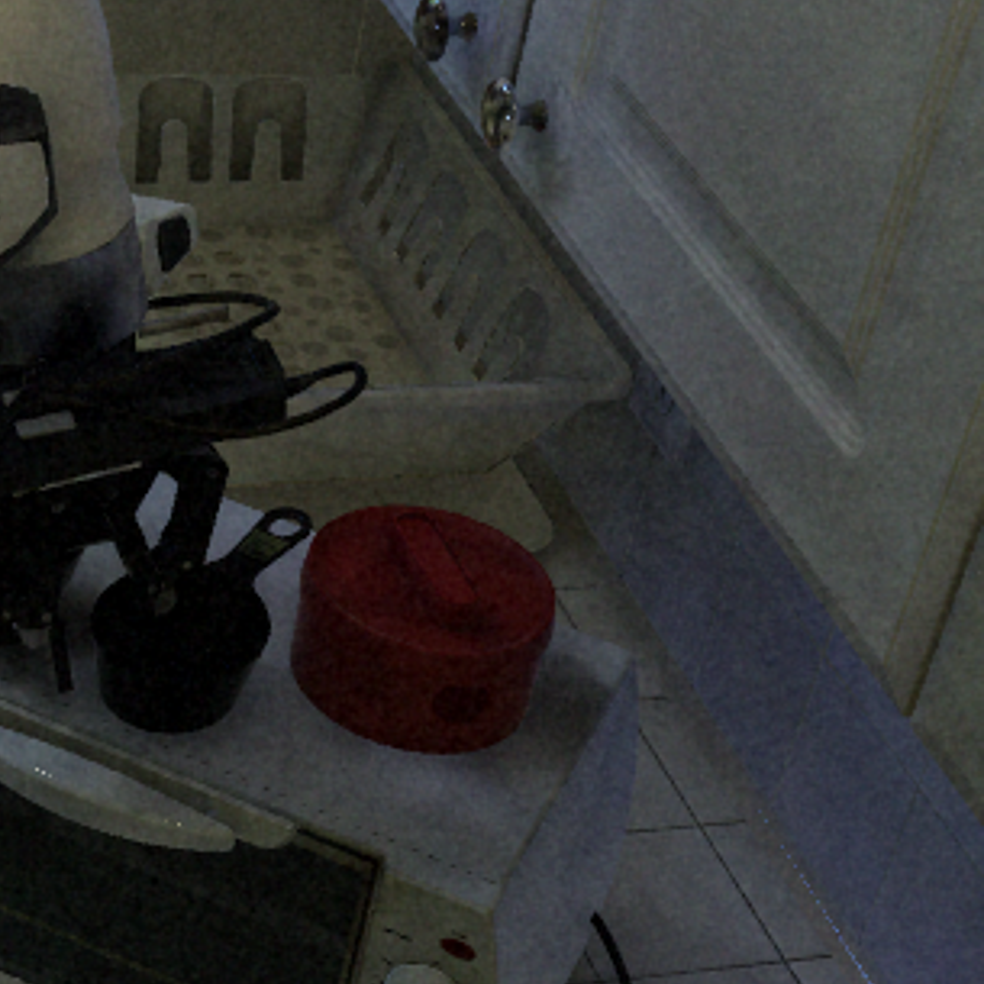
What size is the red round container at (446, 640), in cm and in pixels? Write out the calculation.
Real size ≈ 11.5 cm
Opposite edges: (300, 599), (541, 659)
Apparent size = √((541 - 300)² + (659 - 599)²) = 248 px
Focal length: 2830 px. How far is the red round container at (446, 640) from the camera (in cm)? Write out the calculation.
Distance = focal length × real size / apparent size = 2830 × 11.5 / 248 = 131.2 cm
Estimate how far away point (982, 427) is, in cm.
87.9
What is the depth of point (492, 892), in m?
1.252
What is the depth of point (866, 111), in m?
0.932
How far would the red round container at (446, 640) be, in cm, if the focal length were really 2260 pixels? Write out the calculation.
Distance = focal length × real size / apparent size = 2260 × 11.5 / 248 = 104.8 cm
